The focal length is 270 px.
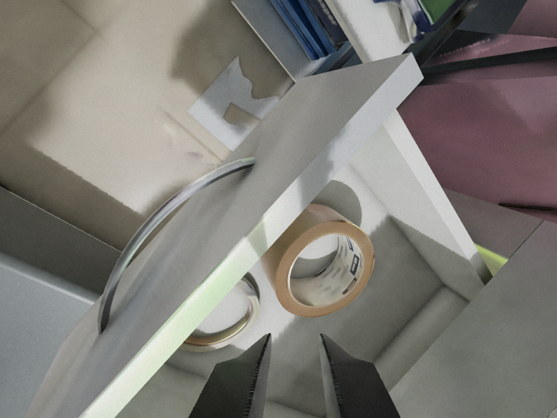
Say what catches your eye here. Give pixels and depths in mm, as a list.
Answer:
- white paper scrap (213, 96): 729 mm
- brown packing tape roll (351, 277): 269 mm
- narrow tape roll (253, 315): 283 mm

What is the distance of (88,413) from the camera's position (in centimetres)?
13.3

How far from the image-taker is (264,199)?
0.445ft

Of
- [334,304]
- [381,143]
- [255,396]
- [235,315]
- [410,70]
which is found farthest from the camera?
[235,315]

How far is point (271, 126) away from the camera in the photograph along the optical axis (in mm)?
211

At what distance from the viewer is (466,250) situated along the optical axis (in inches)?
8.69

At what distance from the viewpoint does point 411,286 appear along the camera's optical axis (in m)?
0.367

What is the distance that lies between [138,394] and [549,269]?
34.8 cm

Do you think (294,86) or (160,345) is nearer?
(160,345)

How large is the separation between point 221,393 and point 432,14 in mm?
514

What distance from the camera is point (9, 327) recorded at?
1.690 feet

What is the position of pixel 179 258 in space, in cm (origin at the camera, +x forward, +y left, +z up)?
(17.1, 6.1, -3.1)

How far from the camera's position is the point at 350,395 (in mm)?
63

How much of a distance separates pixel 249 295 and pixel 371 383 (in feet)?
0.702

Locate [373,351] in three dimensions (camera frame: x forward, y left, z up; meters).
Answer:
(0.389, -0.141, -0.211)

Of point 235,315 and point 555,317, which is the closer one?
point 555,317

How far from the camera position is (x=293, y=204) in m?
0.130

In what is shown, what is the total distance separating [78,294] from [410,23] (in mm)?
741
